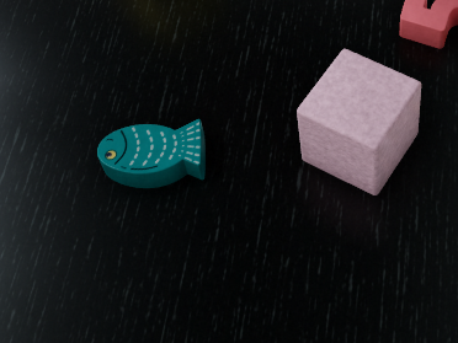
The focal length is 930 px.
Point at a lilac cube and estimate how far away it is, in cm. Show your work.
Location: (355, 105)
Edges: (330, 174), (385, 66)
Size in pixels = √((385 − 330)² + (174 − 66)²) = 121 px
True size ≈ 4.6 cm
Distance = focal length × true size / size in pixels = 930 × 4.6 / 121 = 35.4 cm
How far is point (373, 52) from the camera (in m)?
0.390
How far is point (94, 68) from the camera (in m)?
0.389
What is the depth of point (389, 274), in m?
0.330
